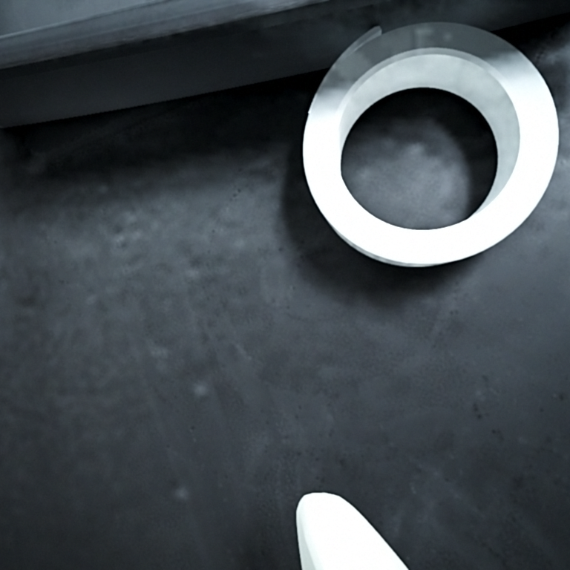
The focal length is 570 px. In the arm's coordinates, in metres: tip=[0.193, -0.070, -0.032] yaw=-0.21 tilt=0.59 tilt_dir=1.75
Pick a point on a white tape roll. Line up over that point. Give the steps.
White tape roll: pixel (516, 87)
Where the gripper would land: (254, 442)
Gap right in the picture: about 0.054 m
Gap up in the picture: about 0.077 m
Picture right, in the arm's axes = (cos(yaw), sin(yaw)) = (cos(-0.21), sin(-0.21)) = (0.978, -0.208)
Picture up, in the arm's axes = (-sin(yaw), cos(yaw)) = (0.208, 0.978)
Move = gap right * picture right + gap up * picture up = 0.054 * (0.978, -0.208) + 0.077 * (0.208, 0.978) = (0.069, 0.064) m
Goal = tip + move = (0.193, -0.070) + (0.069, 0.064) = (0.262, -0.006) m
Distance to move = sqrt(0.069^2 + 0.064^2) = 0.094 m
Already lined up (within 0.02 m)? 0.094 >= 0.02, so no
